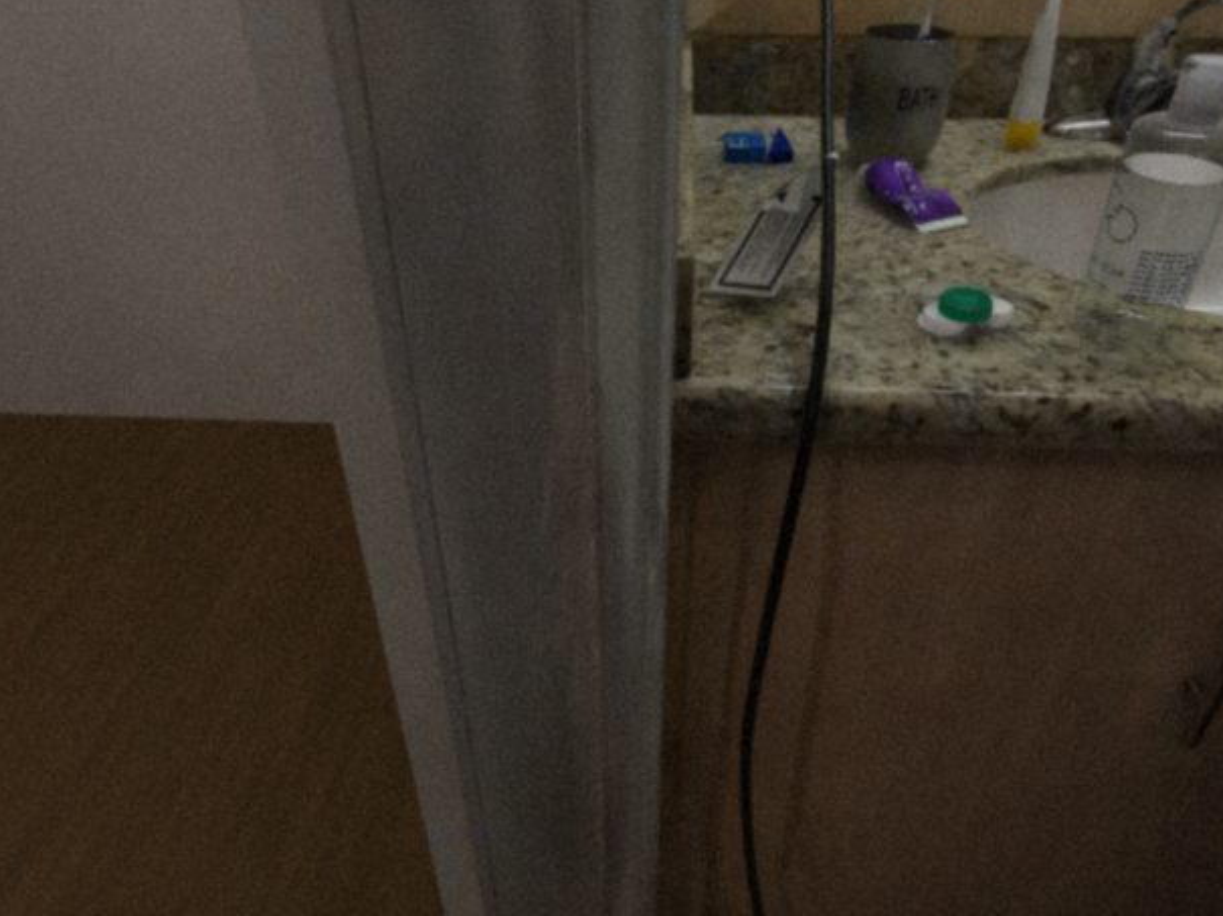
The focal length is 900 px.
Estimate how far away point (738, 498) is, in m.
0.591
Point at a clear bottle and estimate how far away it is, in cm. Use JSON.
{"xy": [1169, 243], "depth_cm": 50.4}
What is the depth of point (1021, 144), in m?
0.855
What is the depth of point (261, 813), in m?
1.201
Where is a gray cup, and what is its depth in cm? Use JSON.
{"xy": [906, 124], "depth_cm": 78.1}
